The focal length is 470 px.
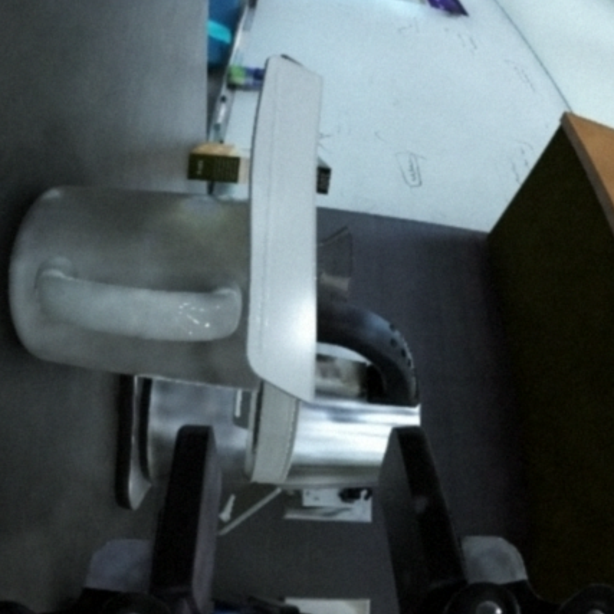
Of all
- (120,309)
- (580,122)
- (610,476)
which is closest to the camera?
(120,309)

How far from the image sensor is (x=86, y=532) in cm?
25.4

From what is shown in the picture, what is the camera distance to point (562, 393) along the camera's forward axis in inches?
22.14

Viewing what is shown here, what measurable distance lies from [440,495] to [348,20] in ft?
5.941

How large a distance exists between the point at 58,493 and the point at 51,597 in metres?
0.059

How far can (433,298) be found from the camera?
29.14 inches

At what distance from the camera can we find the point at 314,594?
0.495 metres

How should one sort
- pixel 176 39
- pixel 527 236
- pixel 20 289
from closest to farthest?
pixel 20 289 < pixel 176 39 < pixel 527 236

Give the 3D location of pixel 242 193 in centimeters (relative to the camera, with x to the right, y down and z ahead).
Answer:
(-13.8, -24.4, 98.9)

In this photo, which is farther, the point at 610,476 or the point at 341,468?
the point at 610,476

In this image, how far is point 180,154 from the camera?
46.2cm

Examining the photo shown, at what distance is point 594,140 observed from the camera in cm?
55.3

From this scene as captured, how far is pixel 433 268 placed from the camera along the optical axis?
0.772 m

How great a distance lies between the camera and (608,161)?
532 millimetres

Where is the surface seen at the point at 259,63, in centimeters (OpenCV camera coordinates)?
(-13.4, -72.0, 126.9)

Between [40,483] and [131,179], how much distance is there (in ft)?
0.664

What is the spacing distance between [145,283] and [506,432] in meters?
0.636

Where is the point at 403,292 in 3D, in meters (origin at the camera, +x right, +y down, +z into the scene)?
(0.152, -0.022, 0.736)

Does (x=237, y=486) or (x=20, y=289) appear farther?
(x=237, y=486)

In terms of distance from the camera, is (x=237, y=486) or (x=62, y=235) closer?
(x=62, y=235)

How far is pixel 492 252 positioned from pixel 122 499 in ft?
2.355

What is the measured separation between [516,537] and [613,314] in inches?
12.85

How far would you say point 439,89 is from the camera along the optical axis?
4.440 feet
